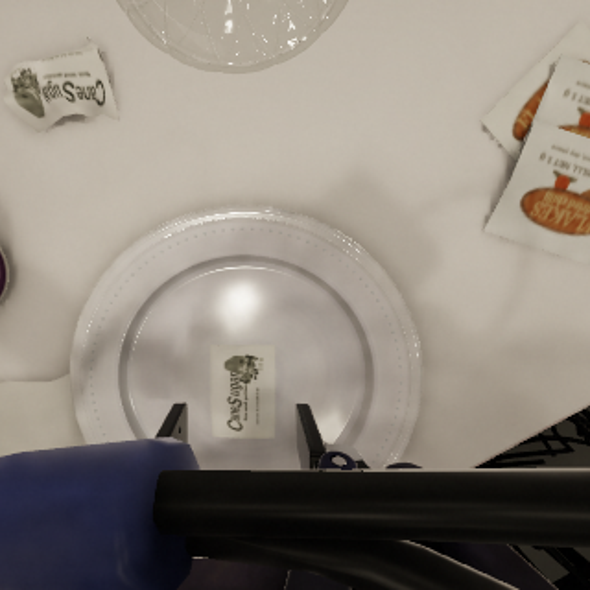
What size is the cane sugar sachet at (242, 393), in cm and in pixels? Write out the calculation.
Real size ≈ 5.5 cm
Endpoints: (242, 345), (242, 438)
Size in pixels = 438 - 345 = 93 px
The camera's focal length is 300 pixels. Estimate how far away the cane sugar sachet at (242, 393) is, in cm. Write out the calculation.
Distance from the camera = focal length × real size / size in pixels = 300 × 5.5 / 93 = 17.7 cm
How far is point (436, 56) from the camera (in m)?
0.148
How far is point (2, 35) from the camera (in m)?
0.148
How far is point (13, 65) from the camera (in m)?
0.150
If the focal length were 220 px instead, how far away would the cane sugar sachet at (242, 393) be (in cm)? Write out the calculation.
Distance from the camera = focal length × real size / size in pixels = 220 × 5.5 / 93 = 13.0 cm
